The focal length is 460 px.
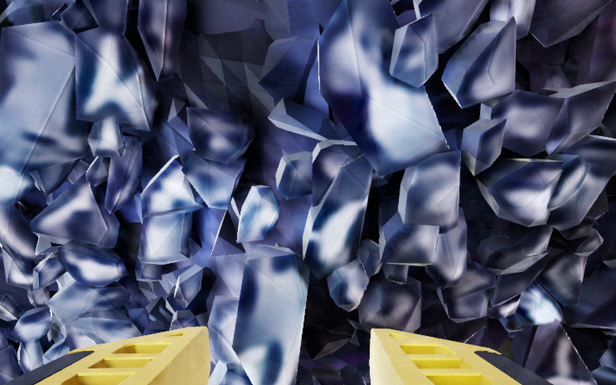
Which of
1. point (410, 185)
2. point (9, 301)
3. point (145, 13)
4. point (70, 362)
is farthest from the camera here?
point (9, 301)

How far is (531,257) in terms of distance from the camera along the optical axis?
0.435 ft

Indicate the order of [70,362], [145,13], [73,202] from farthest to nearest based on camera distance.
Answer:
[73,202] > [145,13] > [70,362]

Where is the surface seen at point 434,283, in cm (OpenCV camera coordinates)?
(4.3, 3.1, 15.7)

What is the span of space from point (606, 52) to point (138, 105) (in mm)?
136

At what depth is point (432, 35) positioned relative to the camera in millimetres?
101

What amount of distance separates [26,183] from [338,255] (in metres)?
0.136

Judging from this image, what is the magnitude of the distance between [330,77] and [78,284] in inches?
5.54

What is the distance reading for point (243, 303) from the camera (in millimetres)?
124

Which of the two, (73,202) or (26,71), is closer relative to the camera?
(26,71)

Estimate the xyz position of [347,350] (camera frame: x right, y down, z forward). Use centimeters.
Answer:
(1.4, 5.6, 16.3)

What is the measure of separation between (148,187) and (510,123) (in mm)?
112

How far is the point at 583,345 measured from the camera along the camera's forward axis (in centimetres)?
18.3

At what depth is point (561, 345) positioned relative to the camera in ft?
0.516

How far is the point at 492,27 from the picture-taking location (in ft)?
0.340

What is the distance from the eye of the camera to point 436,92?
0.120 metres

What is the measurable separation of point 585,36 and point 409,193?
65 mm

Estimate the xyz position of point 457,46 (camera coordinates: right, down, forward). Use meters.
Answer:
(0.038, -0.037, 0.118)

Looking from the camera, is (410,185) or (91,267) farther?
(91,267)

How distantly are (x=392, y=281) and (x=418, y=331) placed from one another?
0.043m

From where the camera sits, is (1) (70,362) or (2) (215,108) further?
(2) (215,108)

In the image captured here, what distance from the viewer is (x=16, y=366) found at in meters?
0.260

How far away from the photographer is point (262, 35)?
137mm
